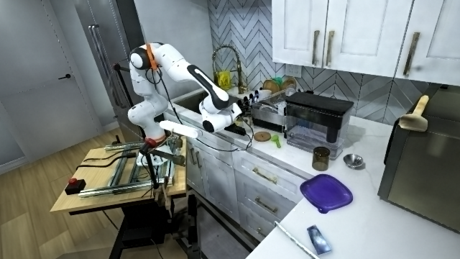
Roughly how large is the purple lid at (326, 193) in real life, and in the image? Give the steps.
Real size: about 16.6 cm
Opposite edges: (311, 178), (340, 207)
Size in the image = sqrt((340 - 311)^2 + (207 - 178)^2) = 41 px
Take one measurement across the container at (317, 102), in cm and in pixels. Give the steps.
Real size: about 27.9 cm
Opposite edges: (288, 97), (349, 108)
Size in the image = sqrt((349 - 288)^2 + (108 - 97)^2) = 62 px
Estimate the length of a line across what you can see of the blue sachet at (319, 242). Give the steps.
Real size: about 10.0 cm
Opposite edges: (311, 225), (325, 253)
Size in the image = sqrt((325 - 311)^2 + (253 - 225)^2) = 31 px
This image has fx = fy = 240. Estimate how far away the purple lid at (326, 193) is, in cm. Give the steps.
Depth = focal length * real size / size in the image = 240 * 16.6 / 41 = 97.2 cm
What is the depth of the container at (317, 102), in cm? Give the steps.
Depth = focal length * real size / size in the image = 240 * 27.9 / 62 = 108.0 cm
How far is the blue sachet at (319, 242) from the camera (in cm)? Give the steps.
Depth = focal length * real size / size in the image = 240 * 10.0 / 31 = 77.4 cm
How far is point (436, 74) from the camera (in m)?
0.840
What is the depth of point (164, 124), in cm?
88.2
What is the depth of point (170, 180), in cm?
133.3
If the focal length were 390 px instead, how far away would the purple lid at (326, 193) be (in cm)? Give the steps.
Depth = focal length * real size / size in the image = 390 * 16.6 / 41 = 157.9 cm
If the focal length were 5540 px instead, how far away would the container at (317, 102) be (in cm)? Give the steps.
Depth = focal length * real size / size in the image = 5540 * 27.9 / 62 = 2493.0 cm
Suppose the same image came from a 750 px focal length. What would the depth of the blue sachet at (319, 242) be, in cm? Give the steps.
Depth = focal length * real size / size in the image = 750 * 10.0 / 31 = 241.9 cm
